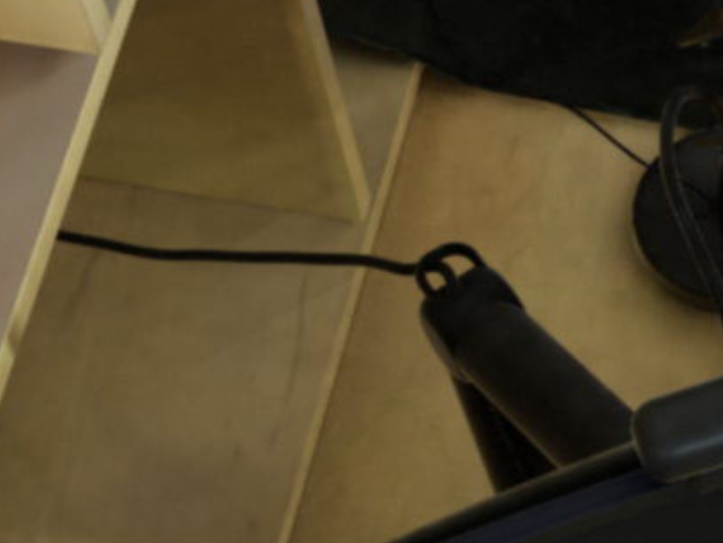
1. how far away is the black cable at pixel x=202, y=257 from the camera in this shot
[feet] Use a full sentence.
The z-distance from the camera to the black cable at pixel x=202, y=257 is 5.5 ft.
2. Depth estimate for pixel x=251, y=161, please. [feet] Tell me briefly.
In camera coordinates, pixel x=251, y=161 has a depth of 6.0 ft.
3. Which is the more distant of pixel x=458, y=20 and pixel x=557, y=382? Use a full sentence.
Given pixel x=458, y=20 and pixel x=557, y=382, the farther one from the lens is pixel x=458, y=20.
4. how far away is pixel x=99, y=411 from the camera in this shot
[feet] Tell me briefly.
Pixel x=99, y=411 has a depth from the camera of 5.9 ft.
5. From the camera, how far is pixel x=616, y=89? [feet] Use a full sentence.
From the look of it, pixel x=616, y=89 is 6.2 ft from the camera.
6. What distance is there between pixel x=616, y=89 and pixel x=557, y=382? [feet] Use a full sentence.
The segment joining pixel x=616, y=89 and pixel x=557, y=382 has a length of 1.6 ft.
